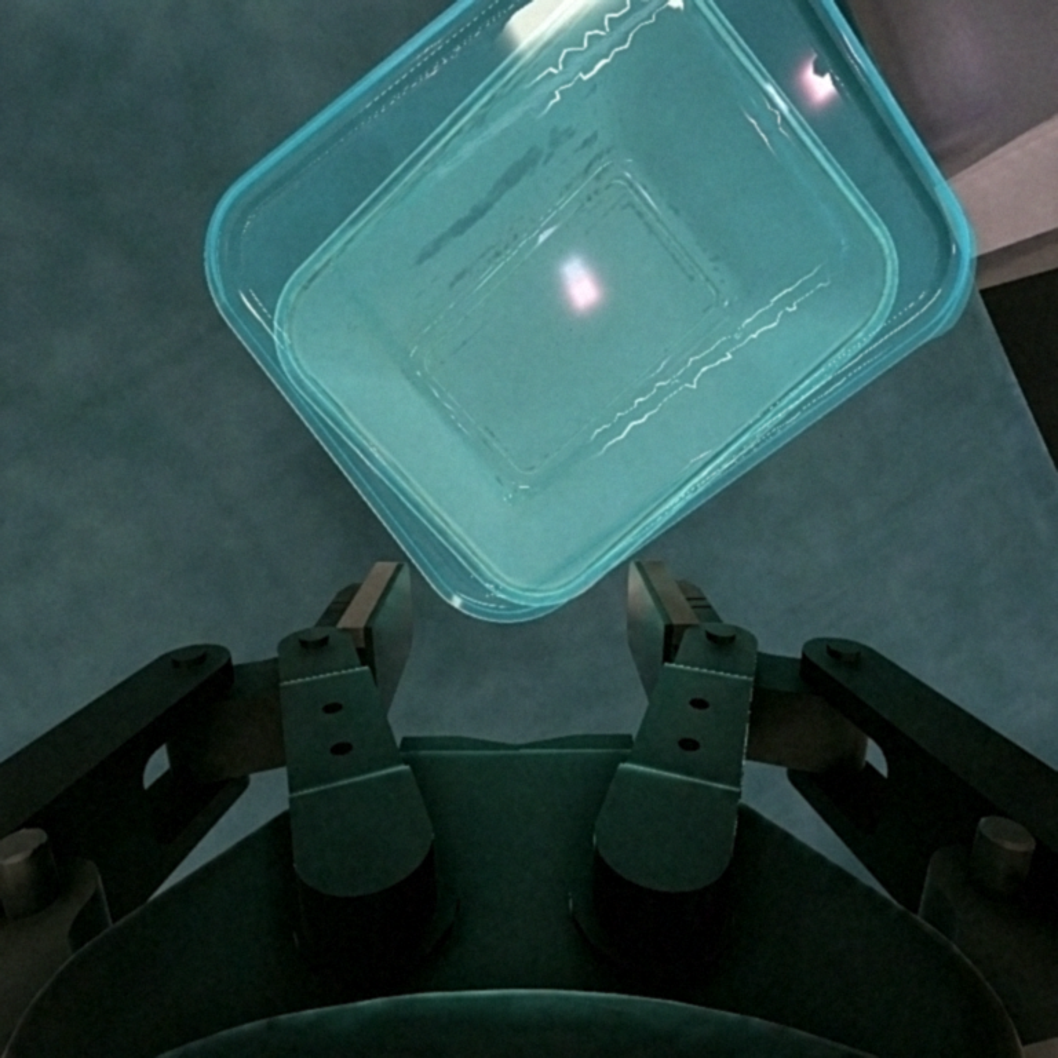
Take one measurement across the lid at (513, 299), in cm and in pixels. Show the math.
Physical size ≈ 14.1 cm
Opposite edges: (317, 439), (864, 51)
Size in pixels = √((864 − 317)² + (439 − 51)²) = 671 px
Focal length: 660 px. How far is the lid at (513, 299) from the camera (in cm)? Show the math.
Distance from the camera = focal length × physical size / size in pixels = 660 × 14.1 / 671 = 13.9 cm
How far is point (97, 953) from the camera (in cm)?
5.8
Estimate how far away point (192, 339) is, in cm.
22.9
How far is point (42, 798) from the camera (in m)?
0.076
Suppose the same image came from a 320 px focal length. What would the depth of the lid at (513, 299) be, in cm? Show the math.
Distance from the camera = focal length × physical size / size in pixels = 320 × 14.1 / 671 = 6.7 cm
